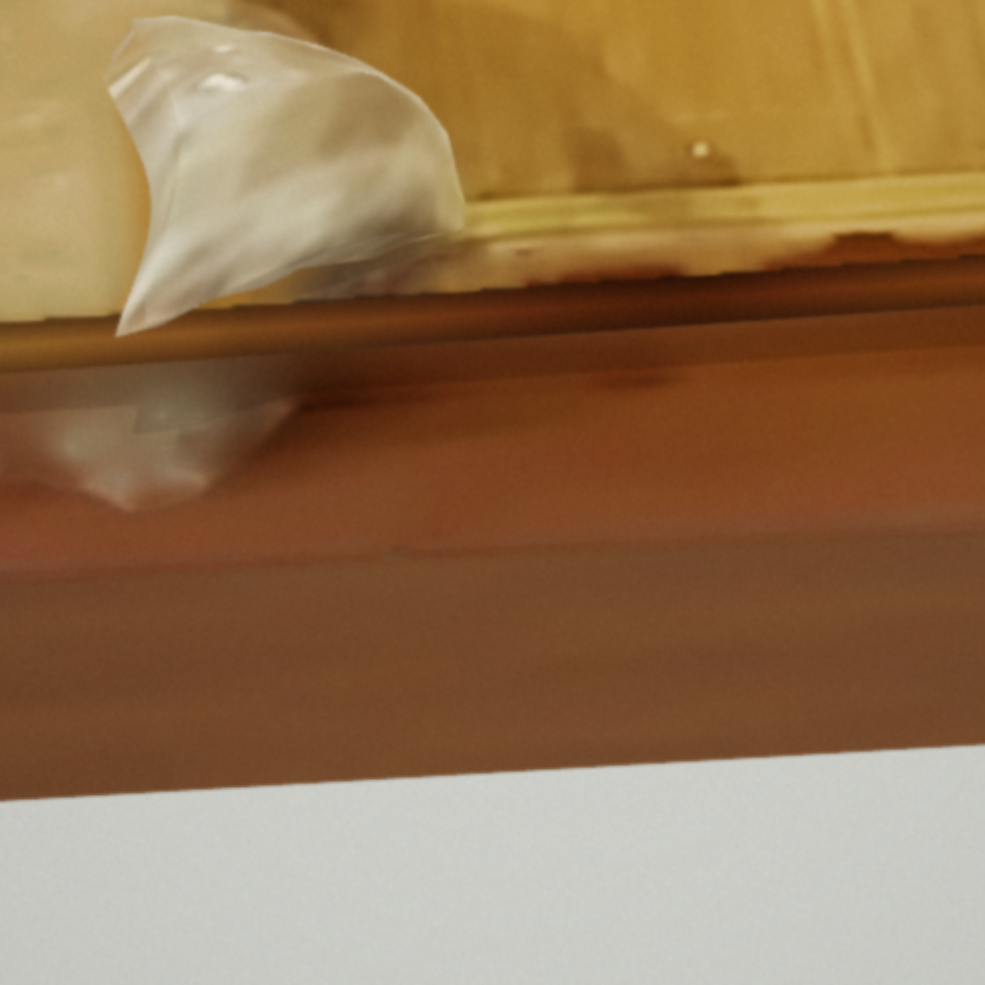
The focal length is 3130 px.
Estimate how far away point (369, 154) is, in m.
0.68
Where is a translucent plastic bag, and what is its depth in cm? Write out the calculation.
Position in the image: (343, 168)
Edges: (147, 176), (454, 159)
Size in the image = sqrt((454 - 147)**2 + (176 - 159)**2) = 307 px
Physical size ~ 6.8 cm
Depth = focal length * physical size / size in the image = 3130 * 6.8 / 307 = 69.3 cm
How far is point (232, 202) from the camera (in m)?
0.68
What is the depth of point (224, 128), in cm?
68.8
